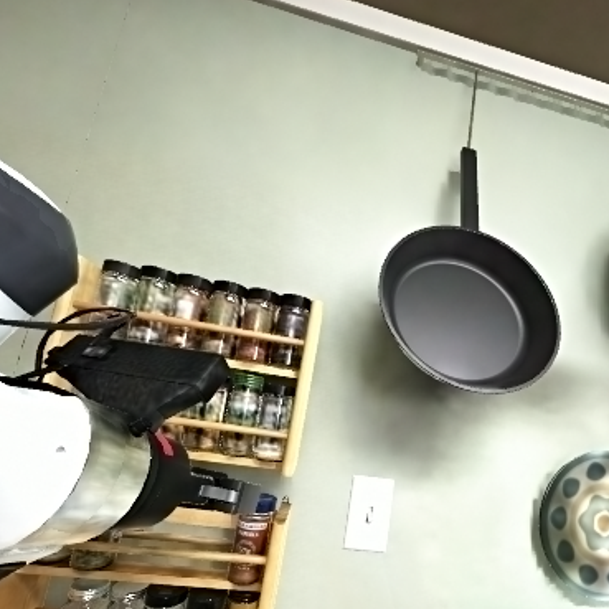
[INFO] the paprika jar at x=248, y=525 depth from viewpoint (inches): 15
[INFO] farther target (the point at x=555, y=461, the point at x=561, y=155): point at x=561, y=155
[INFO] viewer distance to the point at x=45, y=571 (inches): 16
